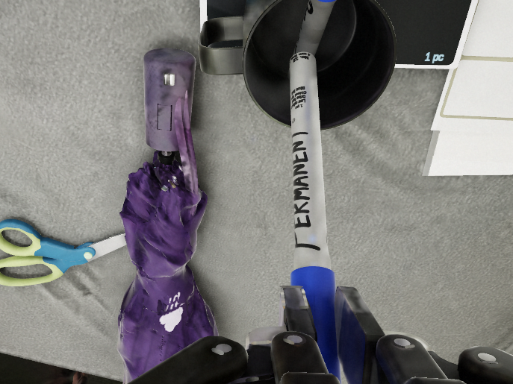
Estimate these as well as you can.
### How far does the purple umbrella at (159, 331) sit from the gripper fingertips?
Approx. 33.8 cm.

